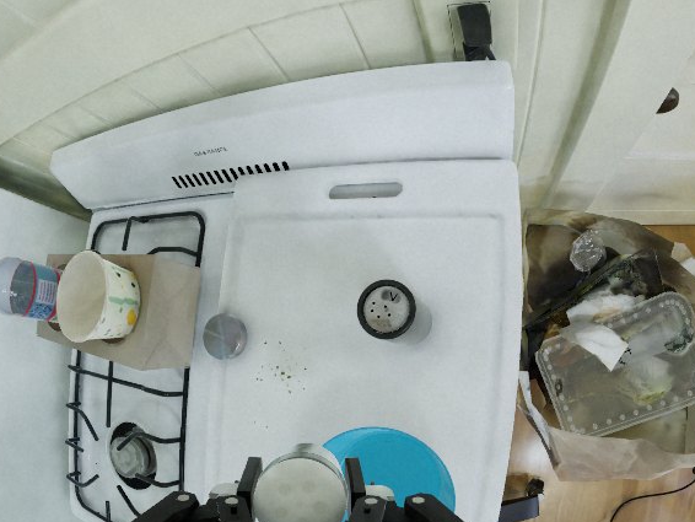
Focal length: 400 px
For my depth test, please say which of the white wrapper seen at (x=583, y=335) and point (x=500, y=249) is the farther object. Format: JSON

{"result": "white wrapper seen at (x=583, y=335)"}

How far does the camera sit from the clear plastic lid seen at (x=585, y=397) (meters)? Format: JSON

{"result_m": 0.430}

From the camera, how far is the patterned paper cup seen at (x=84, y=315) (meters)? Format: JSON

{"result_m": 0.353}

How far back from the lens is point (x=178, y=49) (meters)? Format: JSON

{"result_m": 0.296}

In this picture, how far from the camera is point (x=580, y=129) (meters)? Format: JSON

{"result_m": 0.412}

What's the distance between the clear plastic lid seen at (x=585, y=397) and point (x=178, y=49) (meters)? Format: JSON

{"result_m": 0.590}

